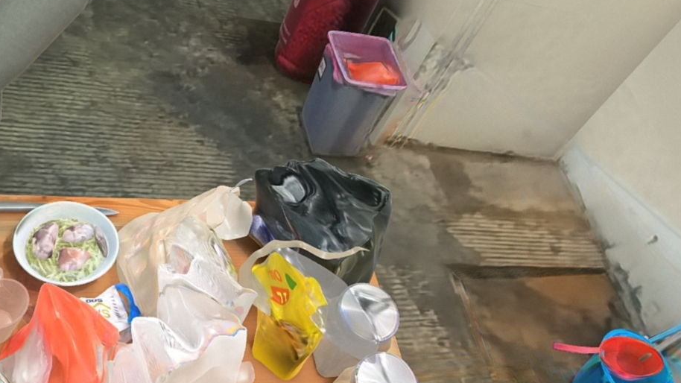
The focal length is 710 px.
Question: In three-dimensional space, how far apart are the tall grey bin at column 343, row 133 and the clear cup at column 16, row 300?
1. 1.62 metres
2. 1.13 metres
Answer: 1

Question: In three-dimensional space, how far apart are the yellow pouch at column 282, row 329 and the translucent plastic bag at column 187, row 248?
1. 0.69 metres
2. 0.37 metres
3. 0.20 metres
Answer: 3

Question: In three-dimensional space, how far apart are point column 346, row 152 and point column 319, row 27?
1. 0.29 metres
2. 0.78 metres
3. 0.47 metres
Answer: 3

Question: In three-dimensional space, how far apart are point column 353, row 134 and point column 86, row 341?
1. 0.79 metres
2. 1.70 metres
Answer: 2

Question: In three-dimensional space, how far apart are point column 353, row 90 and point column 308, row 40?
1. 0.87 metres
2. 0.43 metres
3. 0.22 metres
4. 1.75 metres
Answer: 2

